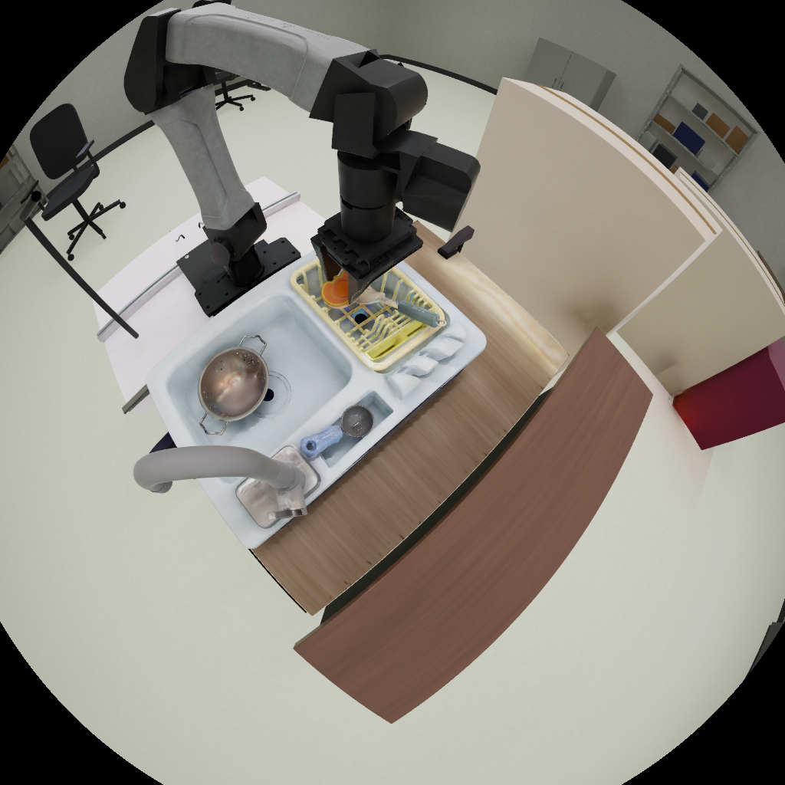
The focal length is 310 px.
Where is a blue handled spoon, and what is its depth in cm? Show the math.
Pixel: (358, 428)
Edge pixels: (305, 455), (371, 411)
Apparent size = sqrt((371 - 305)^2 + (455 - 411)^2) = 79 px
Actual size: about 8.7 cm
Depth = focal length * actual size / apparent size = 310 * 8.7 / 79 = 34.1 cm
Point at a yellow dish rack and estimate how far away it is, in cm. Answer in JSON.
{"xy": [385, 349], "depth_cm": 40.9}
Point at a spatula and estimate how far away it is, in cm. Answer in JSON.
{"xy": [367, 297], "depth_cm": 43.2}
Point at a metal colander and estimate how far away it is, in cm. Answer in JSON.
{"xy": [237, 389], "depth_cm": 38.7}
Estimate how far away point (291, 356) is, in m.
0.420
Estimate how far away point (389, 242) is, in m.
0.311
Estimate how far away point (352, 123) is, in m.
0.162
